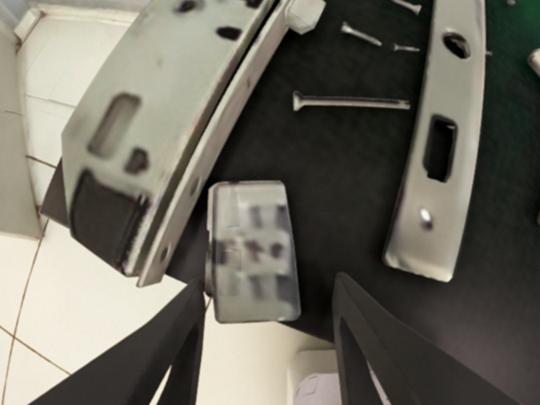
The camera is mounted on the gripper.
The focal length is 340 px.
Input: Robot, how far are your fingertips from the grey block? No need to be exact.
Output: 1 in
Input: Report fingertip-to-long bolt range. No need to be exact.
Output: 3 in
Input: which way to nudge the arm for the metal lock plate near (424, 214), left or right
Output: Right
Input: To get my fingers lined up with the spot at (187, 218), which way and how far do I move sideways? No need to be exact.
Output: Left 1 in
Input: With 1 in more along my pointing direction, would I still be short of the spot at (160, 14)?
Output: Yes
Input: Left or right: which way must the jaws travel to line up with the spot at (160, 14)?
Output: Left
